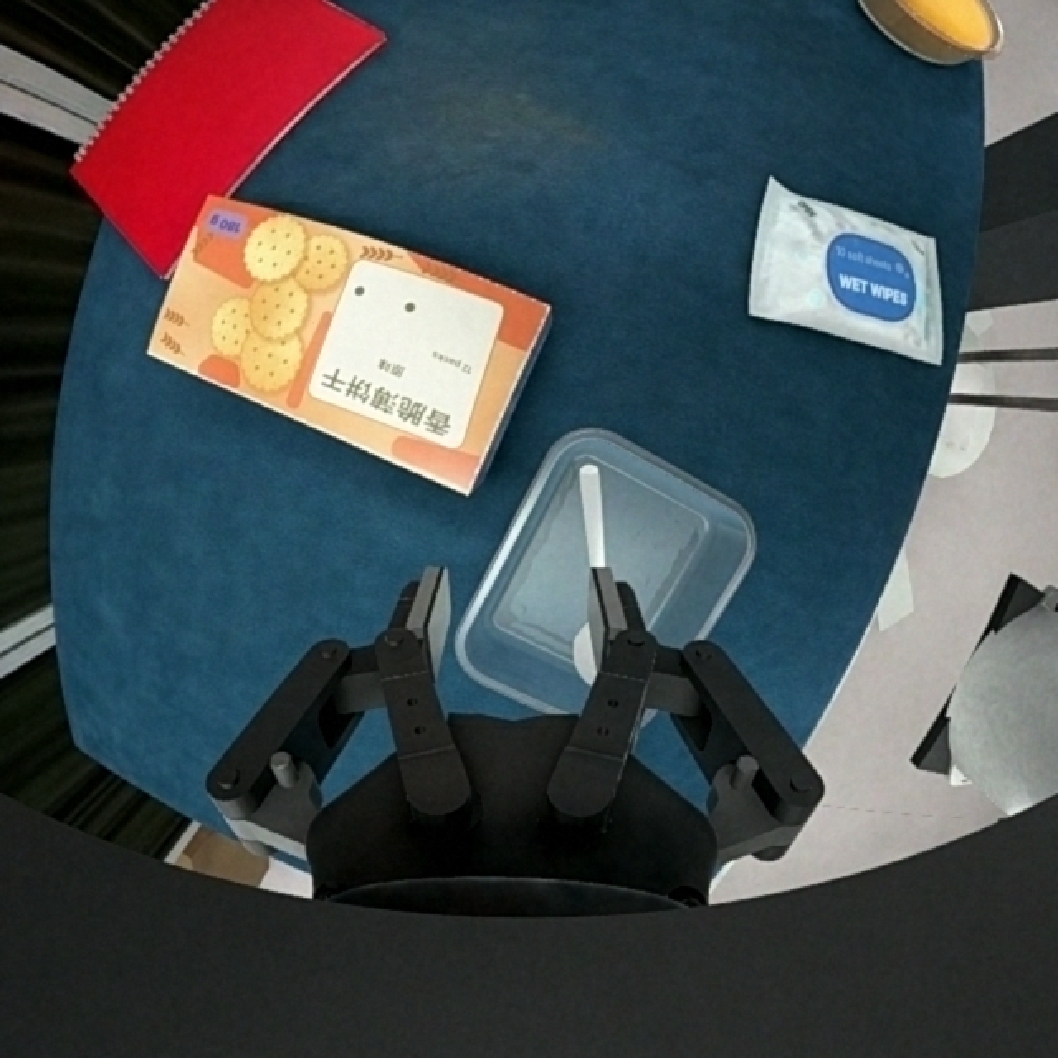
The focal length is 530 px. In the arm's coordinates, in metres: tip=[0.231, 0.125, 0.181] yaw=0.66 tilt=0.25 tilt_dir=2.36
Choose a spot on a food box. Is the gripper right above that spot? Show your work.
Food box: pixel (235, 290)
Going straight down, the gripper lands at: (528, 528)
Gap right in the image ≈ -0.145 m
Gap up in the image ≈ 0.131 m
Image right, in the arm's axes = (cos(yaw), sin(yaw)) = (cos(0.66), sin(0.66)) = (0.790, 0.613)
Image up, in the arm's axes = (-sin(yaw), cos(yaw)) = (-0.613, 0.790)
Move = gap right × image right + gap up × image up = -0.145 × (0.790, 0.613) + 0.131 × (-0.613, 0.790) = (-0.195, 0.015) m
Target = tip + move = (0.231, 0.125) + (-0.195, 0.015) = (0.036, 0.140) m
Length of the move = √((-0.195)² + 0.015²) = 0.196 m
Lined up (within 0.02 m)? 0.196 ≥ 0.02, so no
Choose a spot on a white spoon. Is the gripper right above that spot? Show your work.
White spoon: pixel (592, 509)
Going straight down, the gripper lands at: (528, 528)
Gap right in the image ≈ 0.034 m
Gap up in the image ≈ 0.010 m
Image right, in the arm's axes = (cos(yaw), sin(yaw)) = (cos(0.66), sin(0.66)) = (0.790, 0.613)
Image up, in the arm's axes = (-sin(yaw), cos(yaw)) = (-0.613, 0.790)
Move = gap right × image right + gap up × image up = 0.034 × (0.790, 0.613) + 0.010 × (-0.613, 0.790) = (0.021, 0.029) m
Target = tip + move = (0.231, 0.125) + (0.021, 0.029) = (0.252, 0.154) m
Length of the move = √(0.021² + 0.029²) = 0.036 m
Lined up (within 0.02 m)? 0.036 ≥ 0.02, so no
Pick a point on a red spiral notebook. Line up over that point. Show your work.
Red spiral notebook: pixel (233, 55)
Going straight down, the gripper lands at: (528, 528)
Gap right in the image ≈ -0.198 m
Gap up in the image ≈ 0.325 m
Image right, in the arm's axes = (cos(yaw), sin(yaw)) = (cos(0.66), sin(0.66)) = (0.790, 0.613)
Image up, in the arm's axes = (-sin(yaw), cos(yaw)) = (-0.613, 0.790)
Move = gap right × image right + gap up × image up = -0.198 × (0.790, 0.613) + 0.325 × (-0.613, 0.790) = (-0.356, 0.135) m
Target = tip + move = (0.231, 0.125) + (-0.356, 0.135) = (-0.125, 0.260) m
Length of the move = √((-0.356)² + 0.135²) = 0.381 m
Lined up already (within 0.02 m)? 0.381 ≥ 0.02, so no
